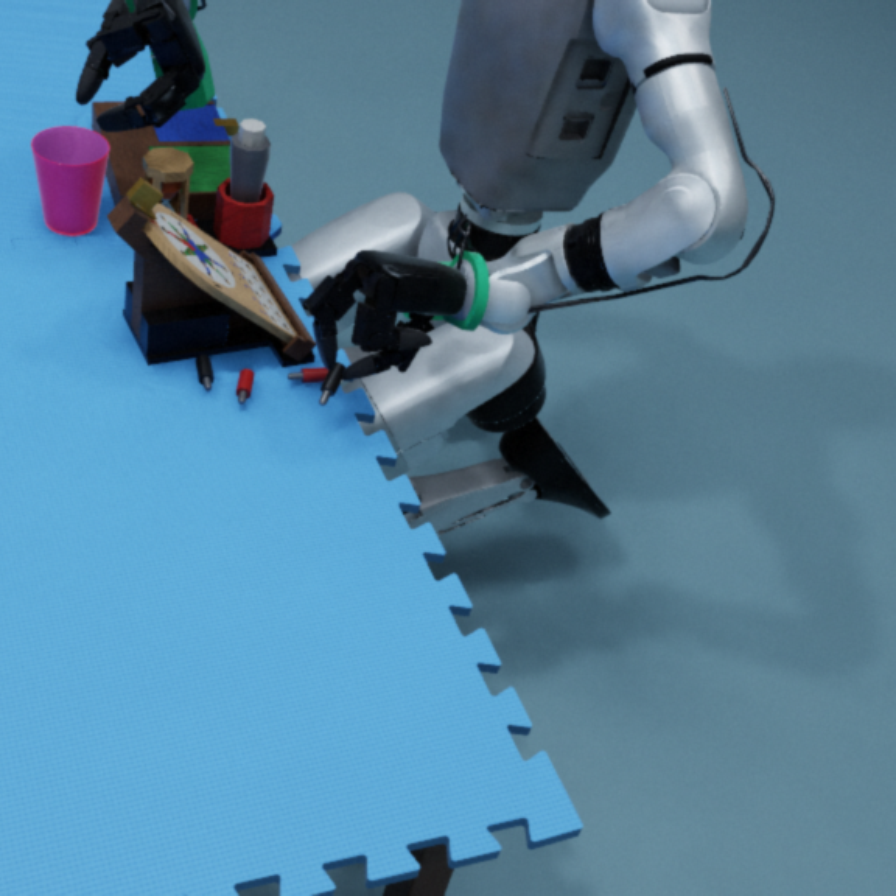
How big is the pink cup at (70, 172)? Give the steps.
True size ≈ 10.6 cm
Edge pixels: (70, 126), (70, 236)
Apparent size = 236 − 126 = 110 px
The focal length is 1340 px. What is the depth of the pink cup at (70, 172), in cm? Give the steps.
Depth = focal length × true size ÷ apparent size = 1340 × 10.6 ÷ 110 = 129.1 cm
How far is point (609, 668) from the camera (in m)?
1.483
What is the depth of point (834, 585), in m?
1.637
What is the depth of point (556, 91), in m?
1.198
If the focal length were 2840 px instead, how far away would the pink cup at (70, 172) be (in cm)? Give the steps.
Depth = focal length × true size ÷ apparent size = 2840 × 10.6 ÷ 110 = 273.7 cm
